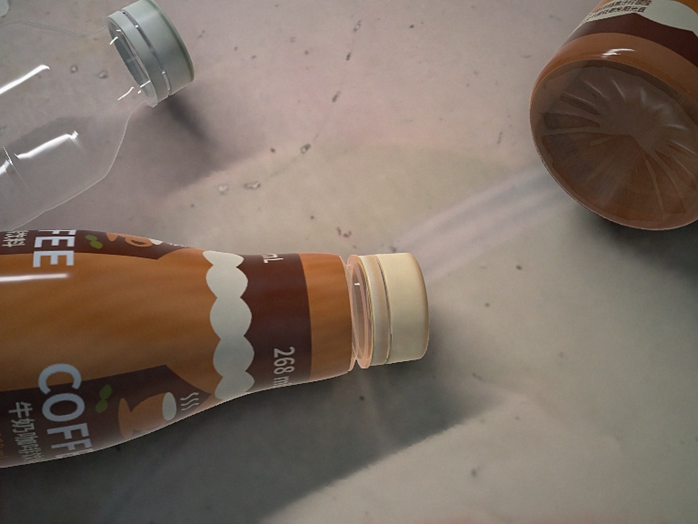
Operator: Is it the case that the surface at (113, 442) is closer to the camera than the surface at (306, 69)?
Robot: Yes.
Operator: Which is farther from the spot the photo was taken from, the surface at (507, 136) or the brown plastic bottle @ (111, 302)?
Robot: The surface at (507, 136), it's more distant.
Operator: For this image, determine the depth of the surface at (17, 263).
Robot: Looks like 24.2 cm.
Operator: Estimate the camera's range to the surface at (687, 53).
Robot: That's 25.3 cm.
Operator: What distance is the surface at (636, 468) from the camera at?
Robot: The camera is 27.0 cm from the surface at (636, 468).
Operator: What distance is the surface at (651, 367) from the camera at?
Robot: It's roughly 28.4 cm from the lens.
